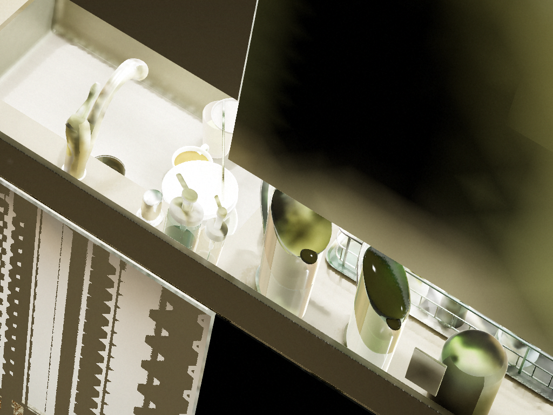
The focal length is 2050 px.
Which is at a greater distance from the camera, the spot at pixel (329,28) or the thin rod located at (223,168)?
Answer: thin rod located at (223,168)
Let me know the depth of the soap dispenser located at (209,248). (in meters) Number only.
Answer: 4.07
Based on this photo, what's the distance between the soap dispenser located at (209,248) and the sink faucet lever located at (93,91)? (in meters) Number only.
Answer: 0.39
